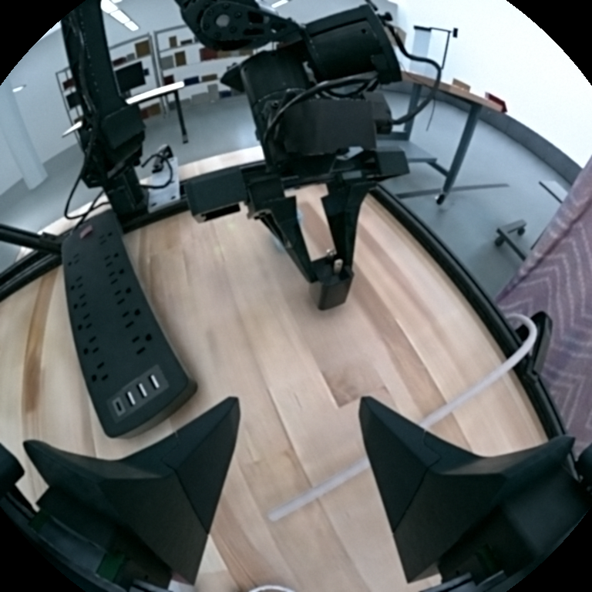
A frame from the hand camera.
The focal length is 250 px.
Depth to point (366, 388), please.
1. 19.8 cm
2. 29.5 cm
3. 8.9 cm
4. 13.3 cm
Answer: 1.
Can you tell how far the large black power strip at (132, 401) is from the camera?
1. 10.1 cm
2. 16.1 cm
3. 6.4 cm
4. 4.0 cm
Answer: 2.
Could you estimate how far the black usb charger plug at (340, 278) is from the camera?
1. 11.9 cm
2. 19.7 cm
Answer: 2.
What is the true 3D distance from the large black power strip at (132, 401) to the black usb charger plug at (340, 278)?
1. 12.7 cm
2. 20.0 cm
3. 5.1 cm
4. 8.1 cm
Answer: 2.
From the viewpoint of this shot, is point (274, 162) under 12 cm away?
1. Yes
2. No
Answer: 2.
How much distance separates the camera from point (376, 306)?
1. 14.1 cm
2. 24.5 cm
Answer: 2.
